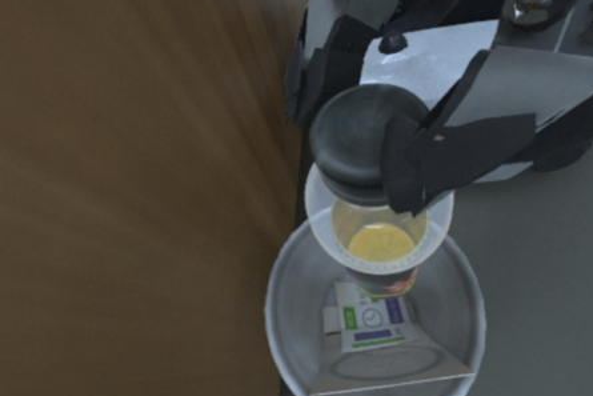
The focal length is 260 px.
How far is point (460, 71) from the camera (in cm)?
42.1
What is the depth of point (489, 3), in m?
0.497
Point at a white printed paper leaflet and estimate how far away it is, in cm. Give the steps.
Position in the image: (364, 324)
Endpoints: (339, 317), (407, 310)
Size in the image = sqrt((407 - 339)^2 + (317 - 310)^2) = 68 px
Physical size ≈ 13.9 cm
Distance = focal length * physical size / size in the image = 260 * 13.9 / 68 = 53.1 cm
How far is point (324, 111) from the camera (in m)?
0.090
